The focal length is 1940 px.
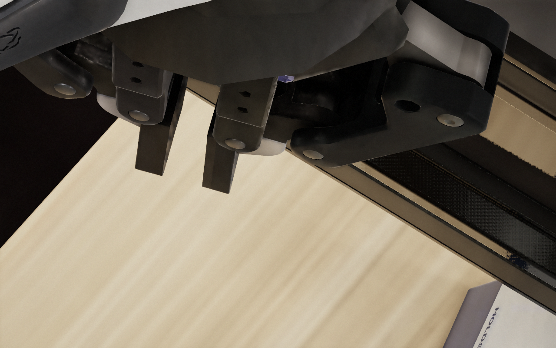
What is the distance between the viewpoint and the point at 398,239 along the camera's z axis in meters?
1.16

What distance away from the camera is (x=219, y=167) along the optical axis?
49.3 centimetres

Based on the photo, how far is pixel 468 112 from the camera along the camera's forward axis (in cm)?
42.1

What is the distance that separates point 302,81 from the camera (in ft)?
1.53

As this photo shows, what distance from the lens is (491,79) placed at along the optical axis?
0.43 metres

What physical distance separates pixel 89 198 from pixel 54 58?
0.67 metres

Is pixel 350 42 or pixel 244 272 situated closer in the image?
pixel 350 42

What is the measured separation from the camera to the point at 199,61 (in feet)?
1.22

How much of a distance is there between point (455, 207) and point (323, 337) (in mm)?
376

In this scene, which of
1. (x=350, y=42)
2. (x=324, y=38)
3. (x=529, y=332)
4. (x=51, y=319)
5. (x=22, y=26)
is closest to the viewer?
(x=22, y=26)

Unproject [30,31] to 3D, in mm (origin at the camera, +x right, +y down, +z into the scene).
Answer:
(-39, -23, 308)

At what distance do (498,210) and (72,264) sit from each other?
39.9cm

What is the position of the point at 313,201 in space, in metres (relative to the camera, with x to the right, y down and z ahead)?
(0.021, 0.016, 1.151)

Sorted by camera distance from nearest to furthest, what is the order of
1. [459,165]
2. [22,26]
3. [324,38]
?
[22,26]
[324,38]
[459,165]

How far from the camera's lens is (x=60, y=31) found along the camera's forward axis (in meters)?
0.31

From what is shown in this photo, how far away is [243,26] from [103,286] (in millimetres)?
770

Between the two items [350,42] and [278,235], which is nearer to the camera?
[350,42]

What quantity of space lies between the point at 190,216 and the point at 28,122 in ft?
2.69

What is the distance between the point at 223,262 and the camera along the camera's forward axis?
1.13 metres

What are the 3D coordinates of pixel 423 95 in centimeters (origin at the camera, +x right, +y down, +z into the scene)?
(3.2, -1.7, 42.0)

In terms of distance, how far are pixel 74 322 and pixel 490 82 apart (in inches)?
27.79

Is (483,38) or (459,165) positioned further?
(459,165)

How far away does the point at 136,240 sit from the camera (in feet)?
3.69
